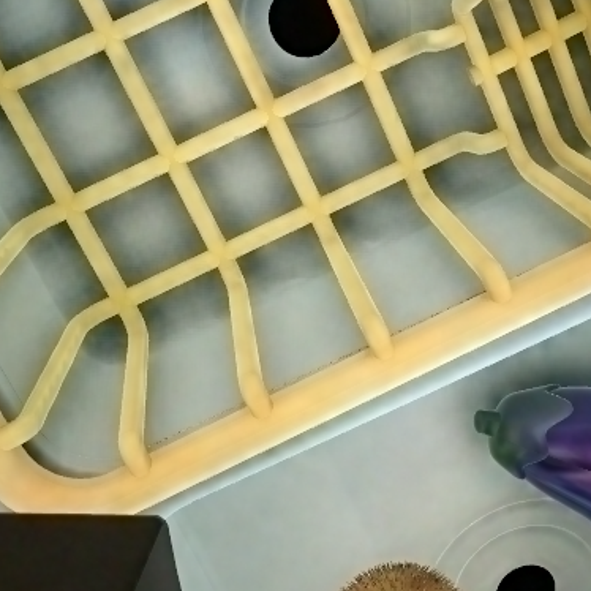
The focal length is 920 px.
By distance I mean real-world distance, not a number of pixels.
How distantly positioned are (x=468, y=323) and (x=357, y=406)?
0.092 feet

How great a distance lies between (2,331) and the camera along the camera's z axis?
0.18 m

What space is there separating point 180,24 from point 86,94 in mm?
27

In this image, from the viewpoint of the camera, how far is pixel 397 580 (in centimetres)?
14.3

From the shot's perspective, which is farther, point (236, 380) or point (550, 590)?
point (550, 590)

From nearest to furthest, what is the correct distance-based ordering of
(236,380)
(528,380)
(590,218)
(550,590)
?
(590,218) → (236,380) → (528,380) → (550,590)

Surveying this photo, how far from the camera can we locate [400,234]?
0.22m

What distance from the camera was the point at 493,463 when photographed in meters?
0.25

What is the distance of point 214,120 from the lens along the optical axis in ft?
0.70

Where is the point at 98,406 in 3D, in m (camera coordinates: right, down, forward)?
(-0.042, 0.024, 0.204)

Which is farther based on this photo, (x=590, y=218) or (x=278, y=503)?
(x=278, y=503)

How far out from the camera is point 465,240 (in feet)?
0.59

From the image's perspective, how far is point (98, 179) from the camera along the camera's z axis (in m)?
0.21

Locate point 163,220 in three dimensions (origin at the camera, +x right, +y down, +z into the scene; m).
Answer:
(-0.031, -0.018, 0.220)

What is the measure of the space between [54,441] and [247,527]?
3.35 inches

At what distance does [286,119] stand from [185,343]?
0.191ft

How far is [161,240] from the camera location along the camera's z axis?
0.22 m
